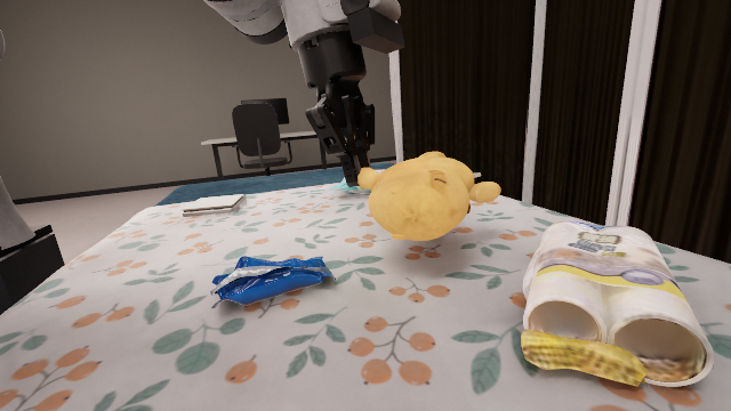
Query: what is distance between the orange plush toy located at (415, 211) and the blue snack packet located at (251, 285)
(A) 36.6 cm
(B) 17.0 cm
Result: B
Query: From the camera, how far is the blue snack packet located at (251, 285)?
(A) 49.3 cm
(B) 31.5 cm
(C) 12.9 cm
(D) 20.1 cm
Result: B
Query: What is the depth value of the kitchen scale located at (215, 206)?
(A) 111.7 cm
(B) 65.9 cm
Result: B
Query: Give an estimate of the distance between the kitchen scale located at (215, 206) and point (557, 236).
(A) 475.7 cm
(B) 59.5 cm
(C) 119.0 cm
(D) 238.0 cm
Result: B
Query: In this image, is point (464, 367) over 10 cm away from the camera?
(A) No
(B) Yes
Result: B
Query: Let me know the depth of the orange plush toy located at (415, 211).
(A) 29.5 cm
(B) 43.2 cm
(C) 92.6 cm
(D) 63.3 cm
Result: A
Query: What is the Euclidean distance between point (242, 271) and point (7, 251)?
(A) 77.6 cm
(B) 49.2 cm
Result: B
